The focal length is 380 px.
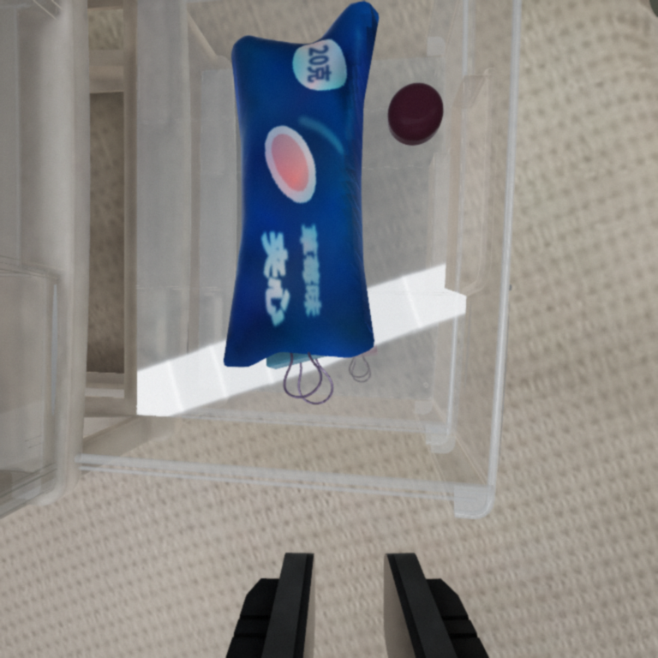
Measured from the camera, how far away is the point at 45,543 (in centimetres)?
26.5

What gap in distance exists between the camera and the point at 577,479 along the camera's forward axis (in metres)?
0.218

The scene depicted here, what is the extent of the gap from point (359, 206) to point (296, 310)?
4.7 centimetres

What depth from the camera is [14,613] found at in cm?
27.0

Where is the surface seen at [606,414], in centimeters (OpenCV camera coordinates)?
(15.7, 4.8, 21.4)

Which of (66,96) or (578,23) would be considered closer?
(66,96)

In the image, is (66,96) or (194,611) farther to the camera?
(194,611)

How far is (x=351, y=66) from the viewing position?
0.140 m

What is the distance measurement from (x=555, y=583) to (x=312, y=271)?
0.236m

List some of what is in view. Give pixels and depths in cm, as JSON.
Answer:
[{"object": "blue binder clip", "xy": [282, 361], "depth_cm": 15.0}, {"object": "blue wrapped packet", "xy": [281, 202], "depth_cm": 13.7}]

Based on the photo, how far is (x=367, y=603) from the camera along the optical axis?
23.7 cm

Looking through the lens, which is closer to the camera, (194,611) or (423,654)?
(423,654)

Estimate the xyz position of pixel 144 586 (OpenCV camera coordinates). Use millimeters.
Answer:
(-125, 174, 256)

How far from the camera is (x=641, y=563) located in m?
0.216

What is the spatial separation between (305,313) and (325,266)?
0.019 metres

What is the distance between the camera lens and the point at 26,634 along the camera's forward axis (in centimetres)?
26.9

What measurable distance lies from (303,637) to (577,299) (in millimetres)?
219

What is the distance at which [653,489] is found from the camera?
21.3 cm
